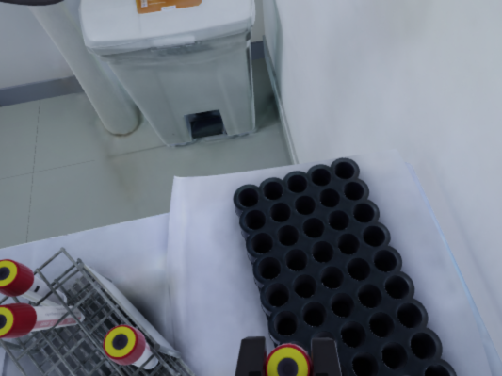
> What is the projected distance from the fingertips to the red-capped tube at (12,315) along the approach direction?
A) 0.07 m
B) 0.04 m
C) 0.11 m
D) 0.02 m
B
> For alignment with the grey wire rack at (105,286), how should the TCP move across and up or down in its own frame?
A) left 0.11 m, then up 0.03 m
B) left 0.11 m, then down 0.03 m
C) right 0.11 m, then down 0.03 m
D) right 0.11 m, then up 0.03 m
B
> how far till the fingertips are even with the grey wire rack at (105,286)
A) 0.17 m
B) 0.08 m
B
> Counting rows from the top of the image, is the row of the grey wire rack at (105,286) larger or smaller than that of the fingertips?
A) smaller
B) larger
A
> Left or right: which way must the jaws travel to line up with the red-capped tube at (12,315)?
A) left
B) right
A
